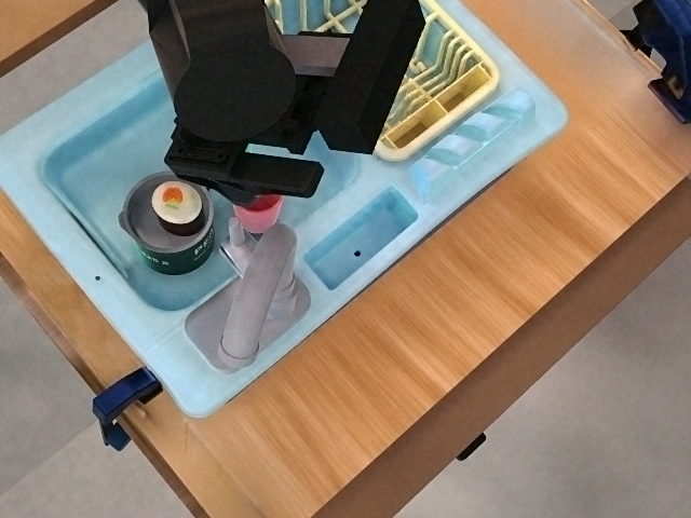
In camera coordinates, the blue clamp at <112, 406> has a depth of 61.1 cm.
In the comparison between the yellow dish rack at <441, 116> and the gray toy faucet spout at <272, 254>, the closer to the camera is the gray toy faucet spout.
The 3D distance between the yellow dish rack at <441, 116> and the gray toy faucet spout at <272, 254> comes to 28.2 cm.
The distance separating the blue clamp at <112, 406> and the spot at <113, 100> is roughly 23.6 cm.
